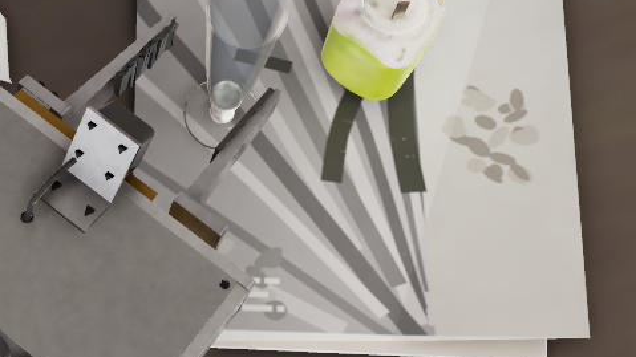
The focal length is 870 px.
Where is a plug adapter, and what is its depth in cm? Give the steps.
Position in the image: (373, 37)
Opposite edges: (339, 4), (422, 56)
Apparent span = √((422 - 339)² + (56 - 4)²) = 98 px
Physical span ≈ 5.4 cm
Depth = focal length × physical span / apparent span = 870 × 5.4 / 98 = 47.9 cm
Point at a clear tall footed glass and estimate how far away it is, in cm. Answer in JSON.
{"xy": [231, 69], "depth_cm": 43.3}
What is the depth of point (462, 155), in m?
0.526
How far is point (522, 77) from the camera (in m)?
0.536
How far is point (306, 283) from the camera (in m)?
0.505
